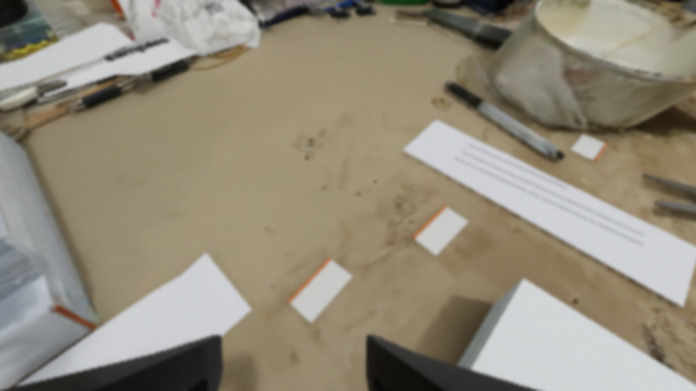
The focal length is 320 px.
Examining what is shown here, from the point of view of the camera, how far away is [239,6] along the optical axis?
389 millimetres

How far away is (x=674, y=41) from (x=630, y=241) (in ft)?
0.76

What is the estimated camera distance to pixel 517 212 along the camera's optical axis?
0.25 meters

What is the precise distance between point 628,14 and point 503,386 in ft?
1.47

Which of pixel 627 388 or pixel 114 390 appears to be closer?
pixel 114 390

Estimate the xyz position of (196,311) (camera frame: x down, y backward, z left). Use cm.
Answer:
(7.2, -18.8, 9.5)

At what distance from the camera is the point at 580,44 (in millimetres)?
394

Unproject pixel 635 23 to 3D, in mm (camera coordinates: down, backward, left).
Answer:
(-171, -357, -282)

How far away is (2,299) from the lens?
5.85 inches

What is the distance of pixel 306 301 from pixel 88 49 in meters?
0.39

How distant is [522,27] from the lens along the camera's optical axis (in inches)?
12.84

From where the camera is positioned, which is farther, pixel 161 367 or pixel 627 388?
pixel 627 388

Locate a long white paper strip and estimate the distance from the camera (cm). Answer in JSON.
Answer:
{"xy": [644, 264], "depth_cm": 22.9}

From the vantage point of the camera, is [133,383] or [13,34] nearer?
[133,383]

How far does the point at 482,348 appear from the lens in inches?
6.13

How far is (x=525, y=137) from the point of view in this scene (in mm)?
298

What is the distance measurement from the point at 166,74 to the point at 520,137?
0.37 meters

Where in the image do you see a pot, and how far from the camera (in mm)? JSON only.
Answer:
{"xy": [557, 74], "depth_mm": 292}

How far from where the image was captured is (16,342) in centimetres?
14.4
